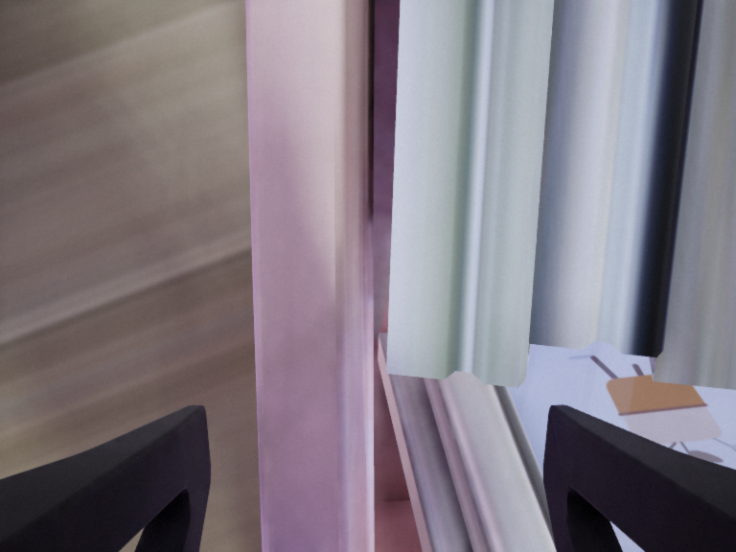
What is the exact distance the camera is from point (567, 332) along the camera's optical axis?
12.2cm

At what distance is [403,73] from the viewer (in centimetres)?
11.1

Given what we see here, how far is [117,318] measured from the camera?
29.5cm

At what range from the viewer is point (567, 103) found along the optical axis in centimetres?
11.6

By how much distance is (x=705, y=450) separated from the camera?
236mm

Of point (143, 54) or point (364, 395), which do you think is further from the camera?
point (143, 54)

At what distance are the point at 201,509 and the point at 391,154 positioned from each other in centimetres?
19.4

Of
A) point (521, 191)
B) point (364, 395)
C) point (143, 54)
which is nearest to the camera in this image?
point (521, 191)

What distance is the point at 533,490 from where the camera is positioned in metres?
0.219

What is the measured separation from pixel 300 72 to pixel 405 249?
1.22 inches

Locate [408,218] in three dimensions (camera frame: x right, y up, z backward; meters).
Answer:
(0.006, 0.009, -0.115)

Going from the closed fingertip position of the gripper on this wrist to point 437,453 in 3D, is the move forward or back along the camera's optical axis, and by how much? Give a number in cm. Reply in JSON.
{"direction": "forward", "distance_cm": 12.3}

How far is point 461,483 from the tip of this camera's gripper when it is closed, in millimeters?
107

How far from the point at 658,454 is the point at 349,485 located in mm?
60

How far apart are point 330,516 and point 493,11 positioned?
84 mm

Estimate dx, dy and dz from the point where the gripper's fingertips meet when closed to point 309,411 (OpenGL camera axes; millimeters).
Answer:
(-11, 5, 0)

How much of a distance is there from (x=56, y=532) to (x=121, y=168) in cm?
23.1

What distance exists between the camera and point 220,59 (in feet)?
0.924

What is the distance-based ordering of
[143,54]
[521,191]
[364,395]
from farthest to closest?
[143,54], [364,395], [521,191]

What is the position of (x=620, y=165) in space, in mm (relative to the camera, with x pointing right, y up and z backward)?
(38, 17, -117)

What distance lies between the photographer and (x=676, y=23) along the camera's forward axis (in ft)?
0.362

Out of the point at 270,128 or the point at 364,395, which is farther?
the point at 364,395

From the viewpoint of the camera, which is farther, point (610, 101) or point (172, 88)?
point (172, 88)

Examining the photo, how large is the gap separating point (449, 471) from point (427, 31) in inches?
6.54

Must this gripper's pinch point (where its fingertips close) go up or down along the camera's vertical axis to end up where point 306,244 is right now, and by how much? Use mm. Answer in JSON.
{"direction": "up", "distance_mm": 32}

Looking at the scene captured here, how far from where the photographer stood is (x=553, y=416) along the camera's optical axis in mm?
122

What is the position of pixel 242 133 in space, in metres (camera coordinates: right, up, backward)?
(-0.046, 0.053, -0.288)
